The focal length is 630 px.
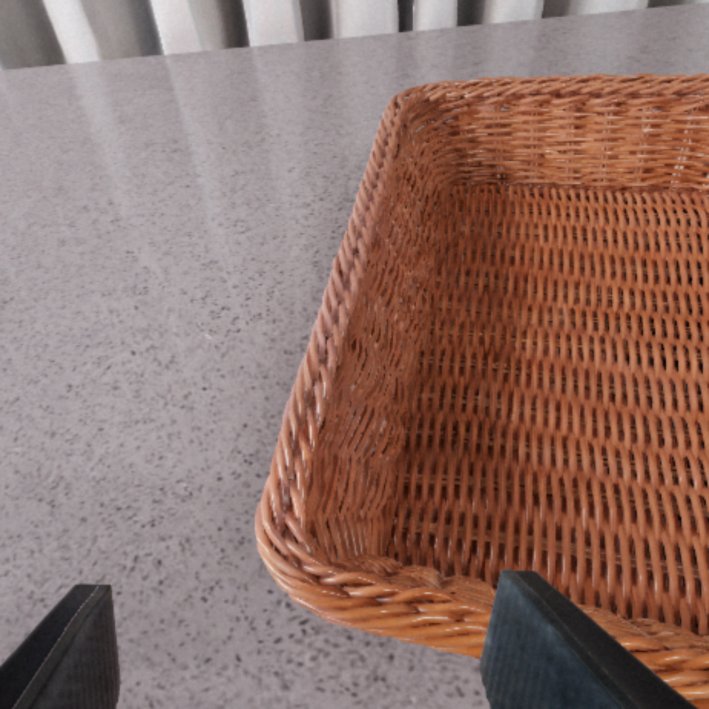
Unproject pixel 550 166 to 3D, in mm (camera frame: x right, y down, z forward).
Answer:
(119, -118, 411)

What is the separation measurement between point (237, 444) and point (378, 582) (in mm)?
136

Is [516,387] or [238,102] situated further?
[238,102]

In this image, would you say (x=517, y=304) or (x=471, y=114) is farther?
(x=471, y=114)

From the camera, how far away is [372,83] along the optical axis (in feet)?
1.821

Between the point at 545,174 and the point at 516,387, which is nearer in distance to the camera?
the point at 516,387

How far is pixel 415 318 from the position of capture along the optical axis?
1.077 feet

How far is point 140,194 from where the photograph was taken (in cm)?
46.1

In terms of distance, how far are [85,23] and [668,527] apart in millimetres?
680

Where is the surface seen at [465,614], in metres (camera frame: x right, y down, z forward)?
(0.030, 0.073, 0.185)

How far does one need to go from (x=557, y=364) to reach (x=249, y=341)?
0.161 m

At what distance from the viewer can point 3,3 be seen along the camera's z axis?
60.4cm

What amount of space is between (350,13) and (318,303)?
0.383 m

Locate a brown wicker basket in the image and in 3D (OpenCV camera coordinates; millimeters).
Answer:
(478, 300), at (64, -30, 352)

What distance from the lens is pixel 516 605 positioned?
0.307 feet

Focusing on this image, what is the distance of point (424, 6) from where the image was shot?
60.9 cm

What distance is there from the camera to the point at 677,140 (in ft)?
1.309

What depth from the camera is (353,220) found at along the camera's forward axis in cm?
31.0
